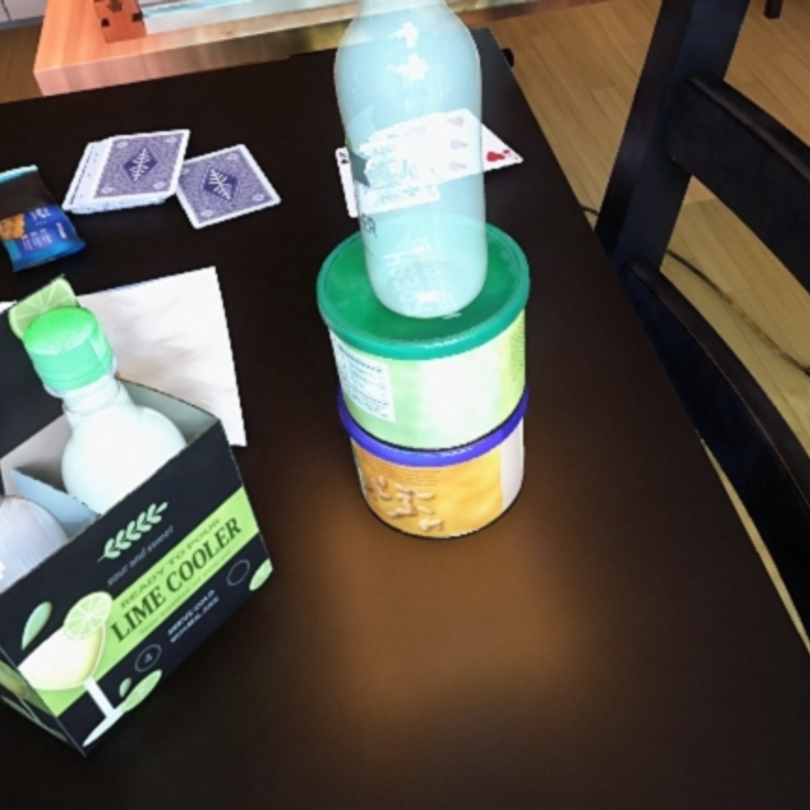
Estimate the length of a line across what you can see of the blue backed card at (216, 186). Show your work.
Real size ≈ 6.3 cm
Edge pixels: (179, 198), (262, 172)
Size in pixels = √((262 - 179)² + (198 - 172)²) = 87 px
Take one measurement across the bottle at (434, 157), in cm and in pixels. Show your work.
Real size ≈ 4.6 cm
Edge pixels: (349, 160), (481, 156)
Size in pixels = √((481 - 349)² + (160 - 156)²) = 132 px
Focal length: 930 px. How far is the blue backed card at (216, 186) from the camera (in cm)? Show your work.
Depth = focal length × real size / size in pixels = 930 × 6.3 / 87 = 67.3 cm
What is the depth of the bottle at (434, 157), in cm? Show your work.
Depth = focal length × real size / size in pixels = 930 × 4.6 / 132 = 32.4 cm
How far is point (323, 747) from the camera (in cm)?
38.1
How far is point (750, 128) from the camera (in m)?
0.485
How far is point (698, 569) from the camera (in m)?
0.425
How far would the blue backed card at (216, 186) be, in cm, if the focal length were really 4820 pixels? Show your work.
Depth = focal length × real size / size in pixels = 4820 × 6.3 / 87 = 349.0 cm
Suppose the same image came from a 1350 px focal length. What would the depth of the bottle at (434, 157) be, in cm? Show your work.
Depth = focal length × real size / size in pixels = 1350 × 4.6 / 132 = 47.0 cm
